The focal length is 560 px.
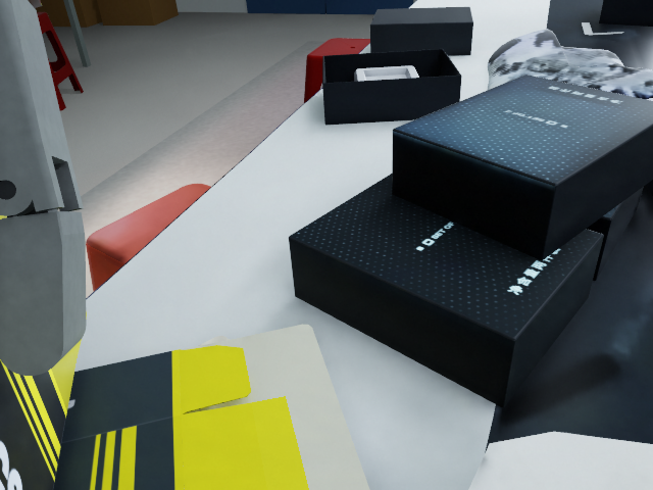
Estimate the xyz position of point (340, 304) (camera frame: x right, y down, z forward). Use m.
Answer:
(0.009, 0.041, 0.381)

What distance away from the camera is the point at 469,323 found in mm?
306

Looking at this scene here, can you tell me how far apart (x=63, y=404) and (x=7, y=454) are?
0.258ft

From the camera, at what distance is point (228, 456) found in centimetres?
26.7

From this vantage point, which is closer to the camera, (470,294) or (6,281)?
(6,281)

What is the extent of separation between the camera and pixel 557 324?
0.35 m

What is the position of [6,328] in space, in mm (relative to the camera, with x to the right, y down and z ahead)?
(-99, 26, 173)

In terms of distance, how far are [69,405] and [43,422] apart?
0.05 meters

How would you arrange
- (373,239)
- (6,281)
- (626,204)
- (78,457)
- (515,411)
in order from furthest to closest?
(626,204) > (373,239) > (515,411) > (78,457) > (6,281)

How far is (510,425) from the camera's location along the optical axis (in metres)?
0.31

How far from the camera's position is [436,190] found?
390mm

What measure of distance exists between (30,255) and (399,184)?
0.29m

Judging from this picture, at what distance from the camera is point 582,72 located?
0.75 m

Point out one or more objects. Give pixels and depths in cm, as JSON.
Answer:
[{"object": "black box", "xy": [507, 174], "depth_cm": 33.8}, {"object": "open box", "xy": [436, 81], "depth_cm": 67.2}]

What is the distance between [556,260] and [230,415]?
215 millimetres

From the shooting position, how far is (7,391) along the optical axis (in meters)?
0.21

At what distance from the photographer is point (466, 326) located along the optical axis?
0.31 m

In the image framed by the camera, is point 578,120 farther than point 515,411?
Yes
